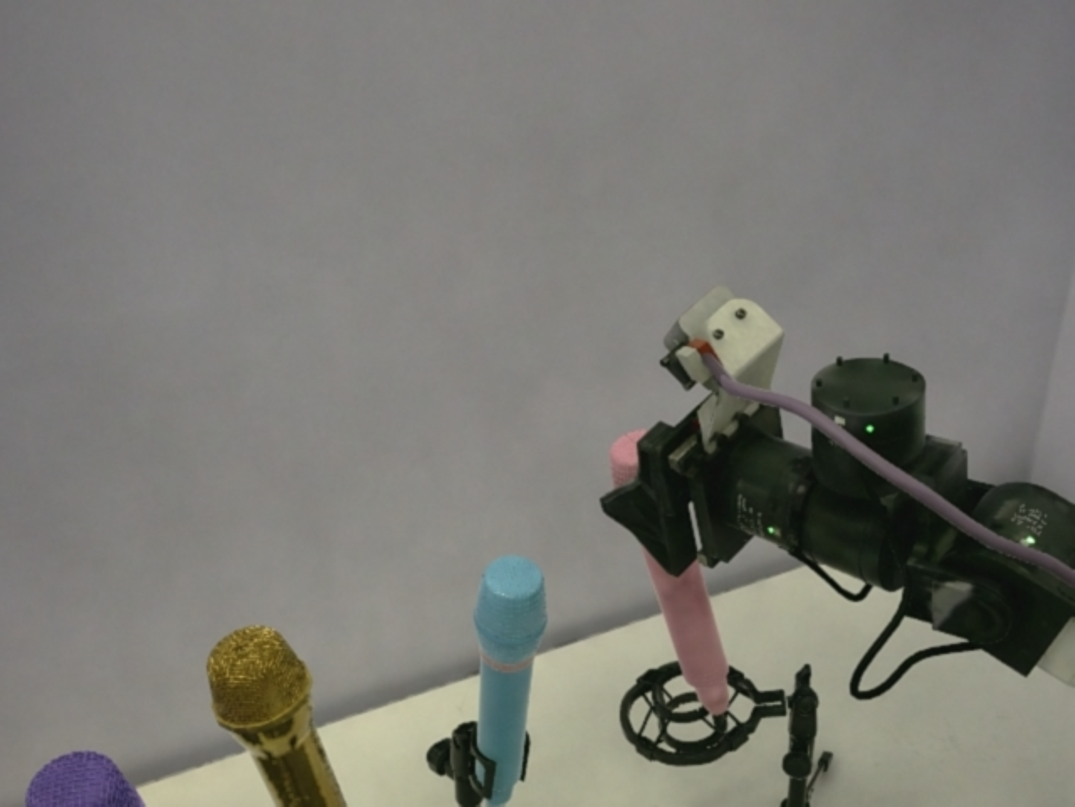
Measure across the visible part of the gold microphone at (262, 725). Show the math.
Physical size ≈ 4.1 cm
Opposite edges: (230, 734), (312, 712)
Apparent size = √((312 − 230)² + (734 − 712)²) = 85 px
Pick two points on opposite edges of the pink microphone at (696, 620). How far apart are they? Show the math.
Physical size ≈ 3.2 cm
Opposite edges: (668, 630), (713, 615)
Apparent size = √((713 − 668)² + (630 − 615)²) = 47 px
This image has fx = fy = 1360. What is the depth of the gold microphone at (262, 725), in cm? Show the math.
Distance from the camera = focal length × physical size ÷ apparent size = 1360 × 4.1 ÷ 85 = 65.6 cm
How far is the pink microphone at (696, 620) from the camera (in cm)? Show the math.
Distance from the camera = focal length × physical size ÷ apparent size = 1360 × 3.2 ÷ 47 = 92.6 cm
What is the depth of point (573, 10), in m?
0.95
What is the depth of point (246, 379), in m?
1.01
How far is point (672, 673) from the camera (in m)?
1.00
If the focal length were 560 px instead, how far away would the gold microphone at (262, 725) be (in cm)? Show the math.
Distance from the camera = focal length × physical size ÷ apparent size = 560 × 4.1 ÷ 85 = 27.0 cm
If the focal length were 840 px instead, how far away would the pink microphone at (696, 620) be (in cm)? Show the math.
Distance from the camera = focal length × physical size ÷ apparent size = 840 × 3.2 ÷ 47 = 57.2 cm
